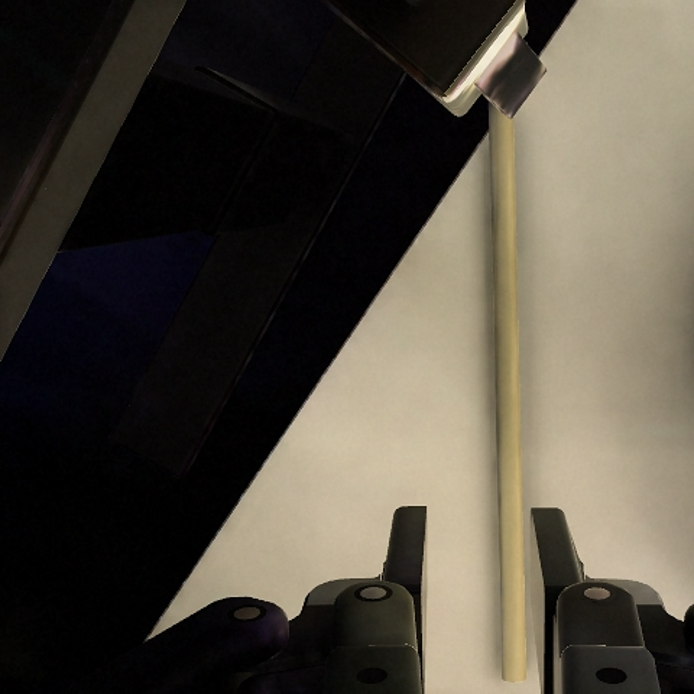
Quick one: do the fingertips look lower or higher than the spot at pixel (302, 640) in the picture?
Higher.
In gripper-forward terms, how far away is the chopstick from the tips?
Approximately 5.4 cm.
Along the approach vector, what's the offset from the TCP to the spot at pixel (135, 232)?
Approximately 27.2 cm.
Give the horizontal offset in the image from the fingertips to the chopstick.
Right 0.6 cm.
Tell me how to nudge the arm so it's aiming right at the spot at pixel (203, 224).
Left 14.3 cm, up 2.4 cm.
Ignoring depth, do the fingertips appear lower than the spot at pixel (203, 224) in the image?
Yes.
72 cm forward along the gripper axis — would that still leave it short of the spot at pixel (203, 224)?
No.
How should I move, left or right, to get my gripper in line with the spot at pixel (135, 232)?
Left.
